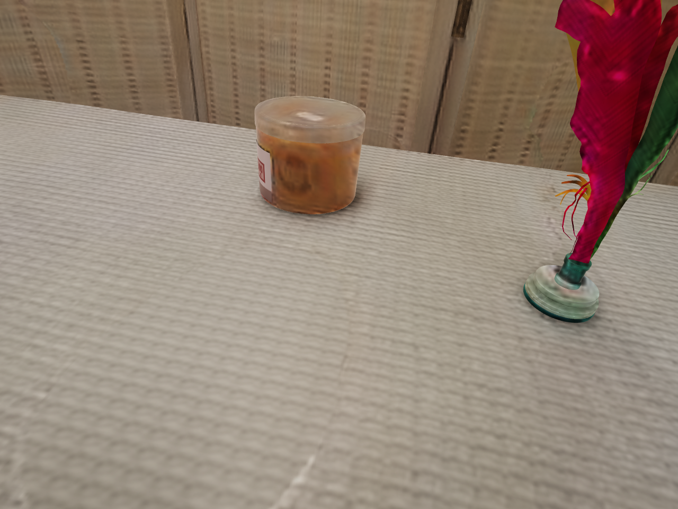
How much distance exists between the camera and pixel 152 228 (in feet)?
0.89

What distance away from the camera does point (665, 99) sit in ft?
0.56

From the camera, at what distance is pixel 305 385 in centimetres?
17.8

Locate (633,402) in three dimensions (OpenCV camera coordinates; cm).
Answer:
(13.7, 6.9, 18.4)

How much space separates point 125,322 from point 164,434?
7.1 centimetres

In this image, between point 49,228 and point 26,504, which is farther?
point 49,228

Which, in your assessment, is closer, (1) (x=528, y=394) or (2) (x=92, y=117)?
(1) (x=528, y=394)

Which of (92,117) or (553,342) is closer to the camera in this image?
(553,342)

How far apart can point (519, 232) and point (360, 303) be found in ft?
0.52

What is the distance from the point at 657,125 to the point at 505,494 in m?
0.17

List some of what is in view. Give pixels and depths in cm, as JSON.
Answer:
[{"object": "red decoration", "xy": [623, 68], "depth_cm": 16.4}, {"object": "clear plastic tub", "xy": [308, 182], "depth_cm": 28.6}]

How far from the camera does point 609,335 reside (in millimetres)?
219

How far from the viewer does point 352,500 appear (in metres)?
0.14

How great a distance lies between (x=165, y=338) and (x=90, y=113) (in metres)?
0.39

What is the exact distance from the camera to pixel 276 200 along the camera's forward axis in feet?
0.99

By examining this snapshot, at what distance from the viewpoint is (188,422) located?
160 millimetres

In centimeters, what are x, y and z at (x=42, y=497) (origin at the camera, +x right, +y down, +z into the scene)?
(-10.1, 8.2, 13.4)

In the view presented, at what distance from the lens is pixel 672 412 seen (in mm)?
181
